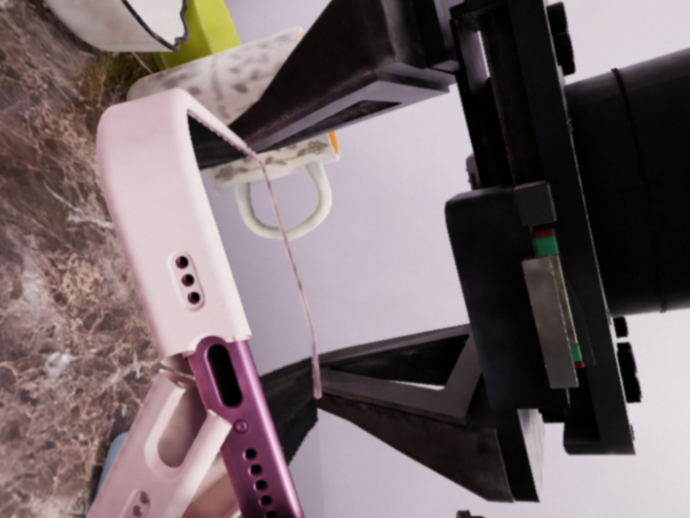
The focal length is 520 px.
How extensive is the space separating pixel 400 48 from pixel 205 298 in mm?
72

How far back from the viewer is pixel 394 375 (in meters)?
0.173

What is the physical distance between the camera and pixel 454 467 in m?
0.124

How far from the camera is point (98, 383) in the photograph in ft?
0.759

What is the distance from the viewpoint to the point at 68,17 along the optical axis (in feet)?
0.874

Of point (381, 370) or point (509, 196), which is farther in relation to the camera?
point (381, 370)

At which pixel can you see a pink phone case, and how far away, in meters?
(169, 180), 0.060 meters

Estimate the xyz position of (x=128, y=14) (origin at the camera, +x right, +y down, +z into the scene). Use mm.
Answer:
(-110, -125, 262)

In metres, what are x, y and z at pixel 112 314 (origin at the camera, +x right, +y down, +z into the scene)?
(-0.115, 0.028, 0.255)

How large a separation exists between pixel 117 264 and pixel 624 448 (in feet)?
0.799

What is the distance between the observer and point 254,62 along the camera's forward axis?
0.306 meters

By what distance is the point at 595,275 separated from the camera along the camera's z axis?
10.1 cm

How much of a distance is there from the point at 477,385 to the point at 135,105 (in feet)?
0.343

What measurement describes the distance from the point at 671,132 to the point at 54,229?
231mm

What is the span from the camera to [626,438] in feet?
0.349

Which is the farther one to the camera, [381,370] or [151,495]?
[381,370]

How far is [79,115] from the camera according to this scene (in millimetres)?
272

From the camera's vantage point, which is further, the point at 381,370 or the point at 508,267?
the point at 381,370
